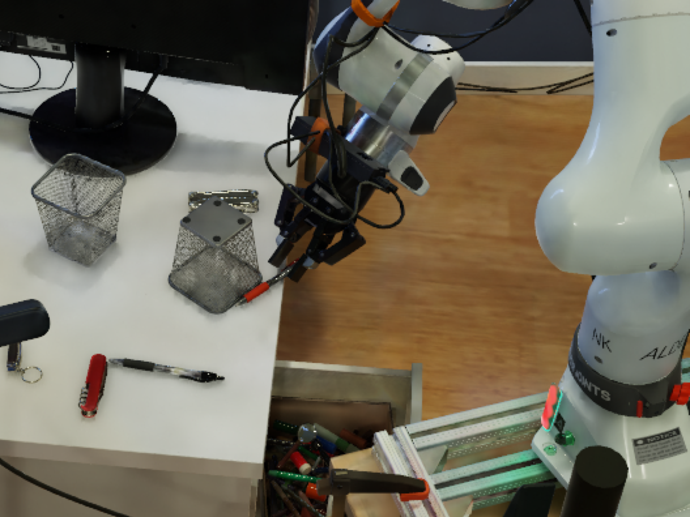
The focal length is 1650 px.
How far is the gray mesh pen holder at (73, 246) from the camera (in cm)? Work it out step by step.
Real size ≈ 13.7 cm
Opposite edges: (56, 252), (96, 161)
Size in pixels = √((96 - 56)² + (252 - 161)²) = 99 px
Depth = focal length × real size / size in pixels = 1650 × 13.7 / 99 = 228.3 cm
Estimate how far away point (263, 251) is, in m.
2.208
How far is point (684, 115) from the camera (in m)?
1.620
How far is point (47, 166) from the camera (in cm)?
231.1
